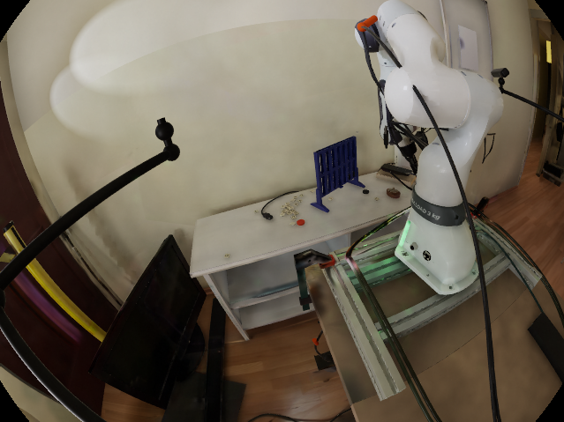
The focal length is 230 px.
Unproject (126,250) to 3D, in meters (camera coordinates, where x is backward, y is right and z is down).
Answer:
(-1.142, -0.944, 0.241)

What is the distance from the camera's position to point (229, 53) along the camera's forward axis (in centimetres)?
76.2

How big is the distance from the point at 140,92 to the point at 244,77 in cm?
46.5

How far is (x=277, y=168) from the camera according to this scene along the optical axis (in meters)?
1.080

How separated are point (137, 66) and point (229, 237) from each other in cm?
85.3

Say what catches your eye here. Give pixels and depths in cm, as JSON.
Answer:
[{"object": "blue game board", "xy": [345, 166], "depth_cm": 95.4}, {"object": "sound bar", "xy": [215, 361], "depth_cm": 97.1}, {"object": "television", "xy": [147, 339], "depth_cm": 76.6}]

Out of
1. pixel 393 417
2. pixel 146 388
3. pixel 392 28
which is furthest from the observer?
pixel 146 388

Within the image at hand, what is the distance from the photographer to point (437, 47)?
0.870ft

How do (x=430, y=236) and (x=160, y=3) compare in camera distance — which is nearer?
(x=430, y=236)

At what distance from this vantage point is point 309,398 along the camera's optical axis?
77.9cm

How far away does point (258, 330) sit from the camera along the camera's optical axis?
114.0 centimetres

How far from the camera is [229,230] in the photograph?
3.014ft

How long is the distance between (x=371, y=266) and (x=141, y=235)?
1187 millimetres

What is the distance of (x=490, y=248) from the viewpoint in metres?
0.436

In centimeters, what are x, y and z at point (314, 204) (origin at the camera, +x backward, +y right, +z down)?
(-95.3, 13.8, -2.6)

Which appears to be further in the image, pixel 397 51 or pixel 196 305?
pixel 196 305

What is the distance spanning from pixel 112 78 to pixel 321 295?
1.155 metres

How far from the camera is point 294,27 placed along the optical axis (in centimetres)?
74.4
